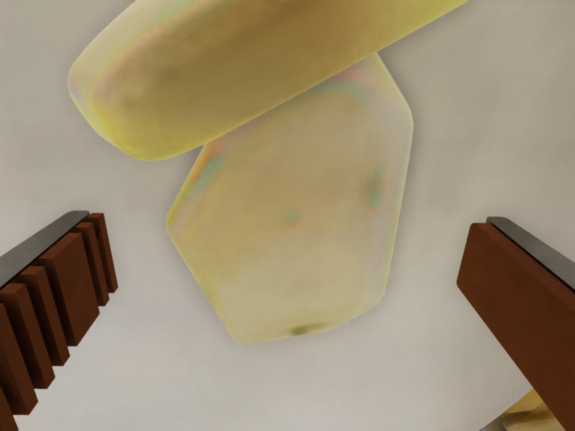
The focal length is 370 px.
1. Compute the distance from the fingertips to the point at column 560, row 122.
around 0.070 m
2. Would you say the point at column 203, row 356 is left or right of the gripper?
left
3. Quick check: fingertips to the point at column 555, row 206, along the approach axis, how far?
around 0.023 m
4. How far left or right of the fingertips is the point at column 555, row 206?
right: 0.067 m
